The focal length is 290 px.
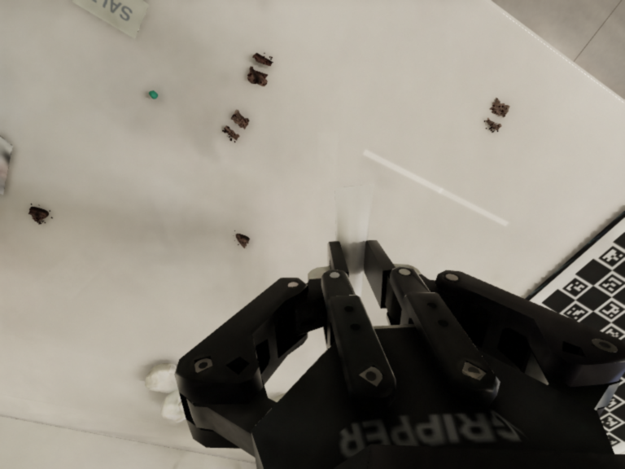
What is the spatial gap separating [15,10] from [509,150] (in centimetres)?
34.3

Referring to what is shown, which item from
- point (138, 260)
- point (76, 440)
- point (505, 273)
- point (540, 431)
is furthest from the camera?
point (76, 440)

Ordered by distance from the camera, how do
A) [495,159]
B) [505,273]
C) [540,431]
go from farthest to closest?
[505,273] > [495,159] > [540,431]

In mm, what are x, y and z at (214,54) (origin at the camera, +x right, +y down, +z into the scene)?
(-64, -117, 189)

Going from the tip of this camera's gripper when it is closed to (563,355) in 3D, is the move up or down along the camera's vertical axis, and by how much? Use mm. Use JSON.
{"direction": "down", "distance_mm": 21}

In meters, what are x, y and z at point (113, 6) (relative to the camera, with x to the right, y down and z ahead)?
(-0.118, -0.136, 0.174)

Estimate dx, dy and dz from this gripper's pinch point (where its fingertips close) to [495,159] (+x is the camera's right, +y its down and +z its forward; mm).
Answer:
(122, -72, 58)

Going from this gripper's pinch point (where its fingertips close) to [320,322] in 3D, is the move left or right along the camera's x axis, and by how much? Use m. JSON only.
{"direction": "left", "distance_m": 0.020}

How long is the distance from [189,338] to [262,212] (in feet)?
0.56

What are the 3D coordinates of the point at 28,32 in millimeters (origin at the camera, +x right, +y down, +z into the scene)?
(-176, -125, 180)

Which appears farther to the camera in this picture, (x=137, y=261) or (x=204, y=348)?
(x=137, y=261)

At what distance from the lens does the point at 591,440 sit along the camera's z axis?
0.06m

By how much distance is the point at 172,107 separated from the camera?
0.20m

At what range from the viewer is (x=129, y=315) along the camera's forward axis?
0.960 ft

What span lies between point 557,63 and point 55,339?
50.2 cm

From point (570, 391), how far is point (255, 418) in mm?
87

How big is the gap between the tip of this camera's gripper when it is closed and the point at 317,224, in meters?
0.08

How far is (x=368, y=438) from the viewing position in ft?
0.21

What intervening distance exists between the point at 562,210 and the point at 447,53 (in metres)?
0.17

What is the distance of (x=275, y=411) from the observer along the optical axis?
0.239 feet

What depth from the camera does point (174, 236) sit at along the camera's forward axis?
25.2cm

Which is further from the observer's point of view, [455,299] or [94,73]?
[94,73]

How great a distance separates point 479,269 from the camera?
0.28 meters

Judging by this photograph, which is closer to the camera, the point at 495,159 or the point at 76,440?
the point at 495,159

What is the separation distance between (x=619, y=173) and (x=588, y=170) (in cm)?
2.8

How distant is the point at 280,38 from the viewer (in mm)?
187

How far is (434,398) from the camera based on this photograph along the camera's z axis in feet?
0.24
